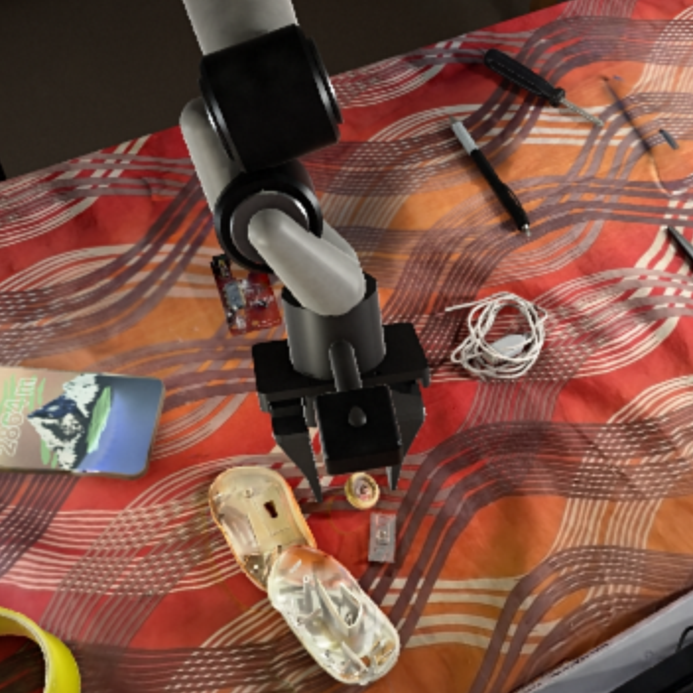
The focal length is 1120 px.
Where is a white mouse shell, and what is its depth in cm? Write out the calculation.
Location: (369, 638)
Opposite edges: (279, 553), (381, 675)
Size in the image = √((381 - 279)² + (675 - 553)²) = 159 px
Physical size ≈ 10.1 cm
Distance from the camera = focal length · physical size / size in the image = 1120 · 10.1 / 159 = 71.1 cm
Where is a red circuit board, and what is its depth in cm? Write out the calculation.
Location: (235, 290)
Opposite edges: (220, 298), (271, 283)
Size in the image = √((271 - 220)² + (298 - 283)²) = 53 px
Physical size ≈ 3.9 cm
Distance from the camera = focal length · physical size / size in the image = 1120 · 3.9 / 53 = 82.4 cm
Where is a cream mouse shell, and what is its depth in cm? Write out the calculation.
Location: (256, 508)
Opposite edges: (228, 541), (297, 503)
Size in the image = √((297 - 228)² + (541 - 503)²) = 79 px
Physical size ≈ 5.1 cm
Distance from the camera = focal length · physical size / size in the image = 1120 · 5.1 / 79 = 72.3 cm
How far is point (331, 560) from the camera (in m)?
0.715
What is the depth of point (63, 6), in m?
2.056
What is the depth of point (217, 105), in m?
0.559
